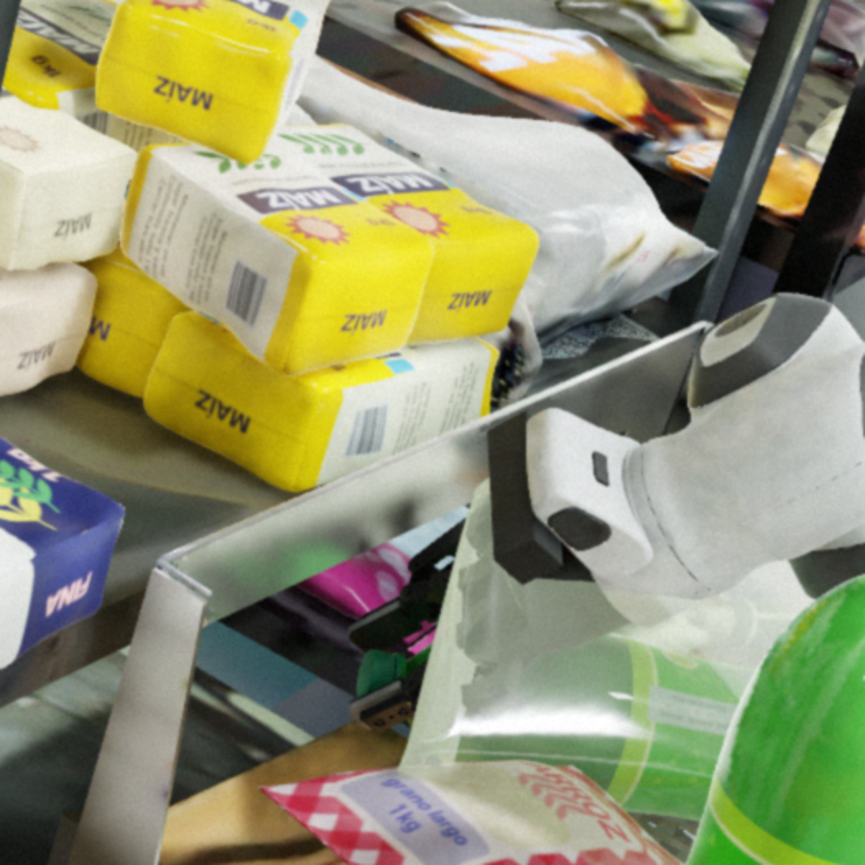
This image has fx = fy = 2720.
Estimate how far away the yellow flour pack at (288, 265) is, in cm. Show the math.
Actual size: about 16.9 cm
Edges: (135, 170), (407, 339)
Size in the image = sqrt((407 - 135)^2 + (339 - 170)^2) = 320 px
Distance = focal length * actual size / size in the image = 2720 * 16.9 / 320 = 143.6 cm
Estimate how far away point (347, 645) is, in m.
2.269
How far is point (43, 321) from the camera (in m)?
1.400
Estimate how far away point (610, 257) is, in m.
1.659
